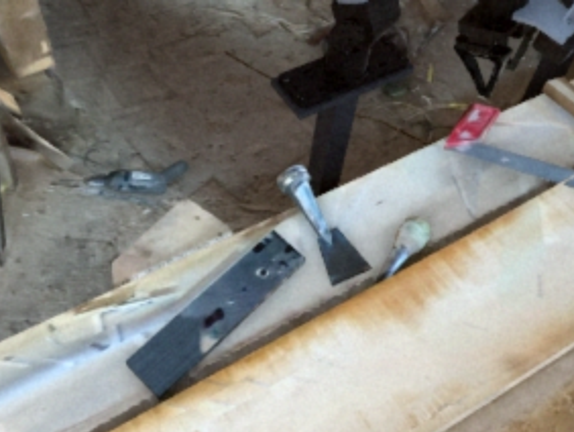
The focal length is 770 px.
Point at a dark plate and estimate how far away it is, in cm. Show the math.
Pixel: (233, 288)
Edge pixels: (199, 294), (232, 330)
Apparent size = sqrt((232 - 199)^2 + (330 - 294)^2) = 49 px
Physical size: about 6.4 cm
Depth = focal length * physical size / apparent size = 770 * 6.4 / 49 = 100.6 cm
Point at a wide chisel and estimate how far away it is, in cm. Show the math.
Pixel: (338, 272)
Edge pixels: (293, 167), (352, 276)
Apparent size = sqrt((352 - 293)^2 + (276 - 167)^2) = 124 px
Physical size: about 17.5 cm
Depth = focal length * physical size / apparent size = 770 * 17.5 / 124 = 108.7 cm
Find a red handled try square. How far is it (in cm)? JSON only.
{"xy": [477, 121], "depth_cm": 120.1}
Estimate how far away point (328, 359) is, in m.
0.908
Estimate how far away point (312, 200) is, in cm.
106.8
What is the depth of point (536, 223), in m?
1.042
